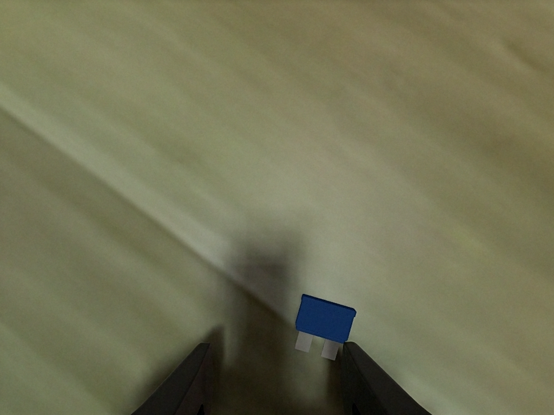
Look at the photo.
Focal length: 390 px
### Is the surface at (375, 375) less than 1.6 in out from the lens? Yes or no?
No

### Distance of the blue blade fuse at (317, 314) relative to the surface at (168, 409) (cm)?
Roughly 6.7 cm

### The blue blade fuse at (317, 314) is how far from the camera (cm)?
Roughly 12.7 cm

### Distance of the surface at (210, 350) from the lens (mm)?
Roughly 101 mm

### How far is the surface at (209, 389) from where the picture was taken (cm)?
Roughly 10.0 cm

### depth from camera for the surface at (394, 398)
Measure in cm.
Roughly 7.2 cm

